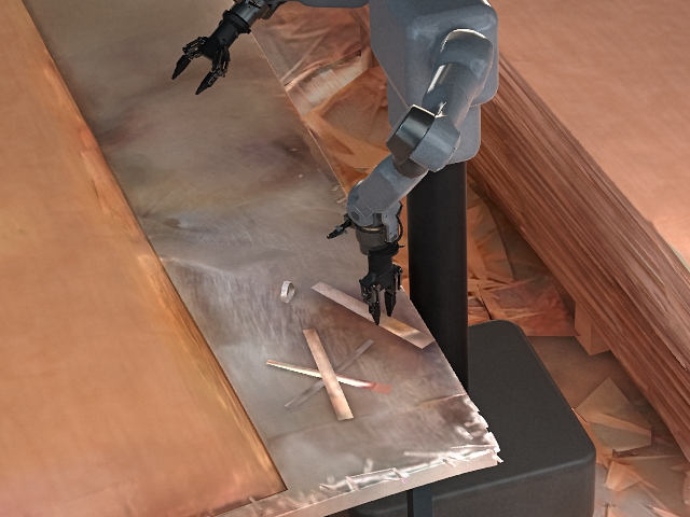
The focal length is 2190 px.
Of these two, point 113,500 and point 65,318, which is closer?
point 113,500

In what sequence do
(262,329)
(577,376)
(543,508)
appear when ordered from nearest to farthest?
(262,329), (543,508), (577,376)

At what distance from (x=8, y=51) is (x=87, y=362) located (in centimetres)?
129.8

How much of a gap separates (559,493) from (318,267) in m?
0.779

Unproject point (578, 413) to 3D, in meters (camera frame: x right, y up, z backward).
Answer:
(0.578, -0.383, -5.422)

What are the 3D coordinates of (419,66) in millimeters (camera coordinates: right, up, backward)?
(148, 381, -4335)

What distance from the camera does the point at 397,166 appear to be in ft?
13.290

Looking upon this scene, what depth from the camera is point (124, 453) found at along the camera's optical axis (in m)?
4.263

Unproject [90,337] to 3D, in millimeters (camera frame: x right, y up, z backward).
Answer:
(-529, -164, -4538)

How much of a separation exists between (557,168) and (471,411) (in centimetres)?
114.8

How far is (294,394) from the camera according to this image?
4358 millimetres

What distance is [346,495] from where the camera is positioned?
4132mm

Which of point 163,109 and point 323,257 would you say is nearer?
point 323,257

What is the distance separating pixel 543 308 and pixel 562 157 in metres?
0.650

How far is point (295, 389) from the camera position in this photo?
4.371m

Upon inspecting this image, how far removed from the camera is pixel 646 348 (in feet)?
16.886

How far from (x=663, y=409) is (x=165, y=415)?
54.37 inches

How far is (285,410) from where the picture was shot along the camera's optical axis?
4.321m

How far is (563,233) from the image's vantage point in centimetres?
546.6

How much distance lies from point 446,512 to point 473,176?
141.4 centimetres

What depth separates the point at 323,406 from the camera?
14.189ft

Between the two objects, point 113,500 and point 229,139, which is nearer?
point 113,500

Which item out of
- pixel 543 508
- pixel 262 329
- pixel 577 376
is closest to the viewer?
pixel 262 329
